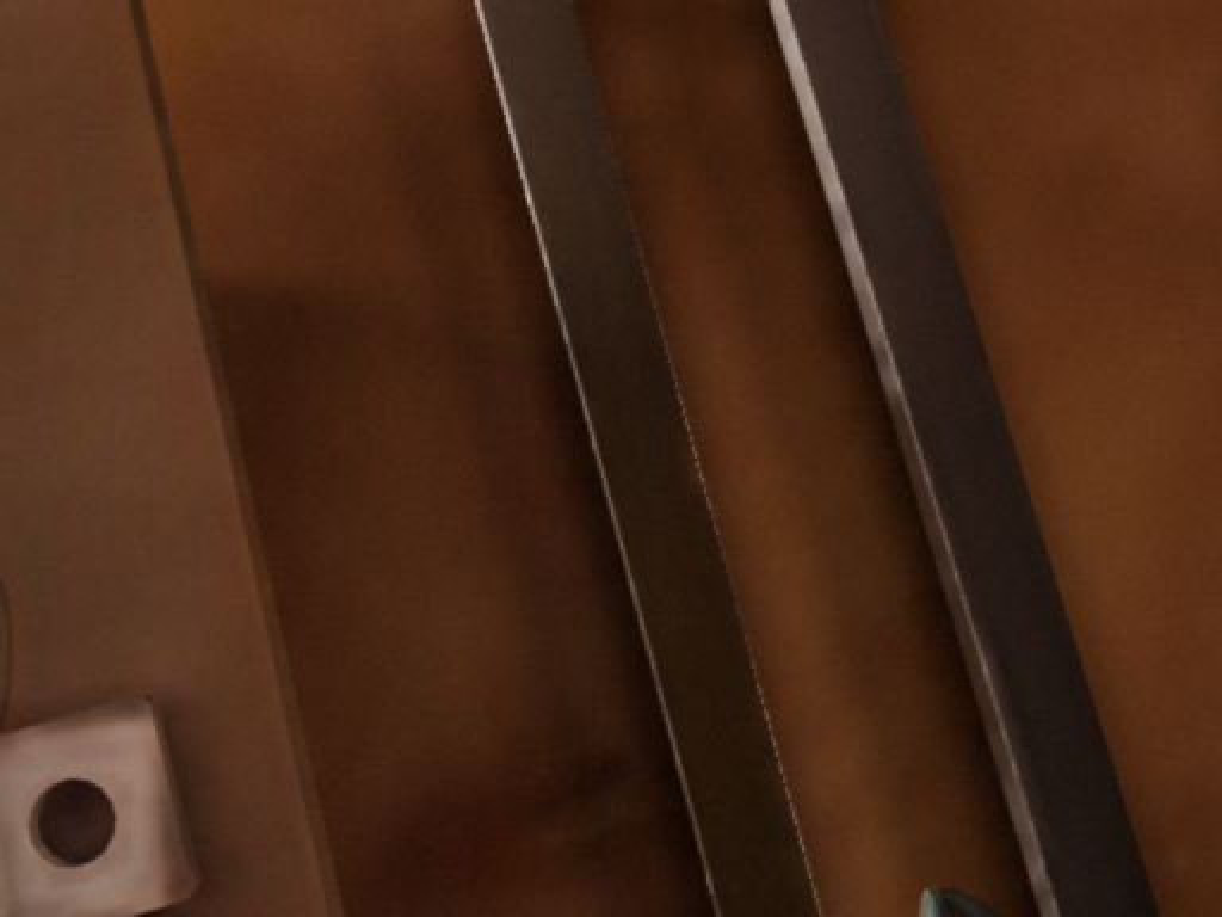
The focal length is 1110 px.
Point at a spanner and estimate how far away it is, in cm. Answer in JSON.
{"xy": [698, 703], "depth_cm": 28.1}
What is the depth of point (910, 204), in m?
0.296
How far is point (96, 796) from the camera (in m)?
0.177
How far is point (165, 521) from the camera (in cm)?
18.2
